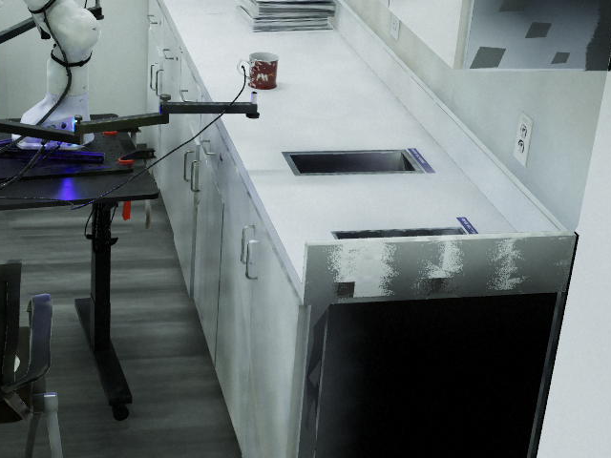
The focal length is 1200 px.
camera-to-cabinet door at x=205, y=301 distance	3.75 m
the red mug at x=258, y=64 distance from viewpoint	3.62 m
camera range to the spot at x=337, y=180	3.06 m
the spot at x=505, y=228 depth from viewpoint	2.87 m
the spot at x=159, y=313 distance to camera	4.10 m
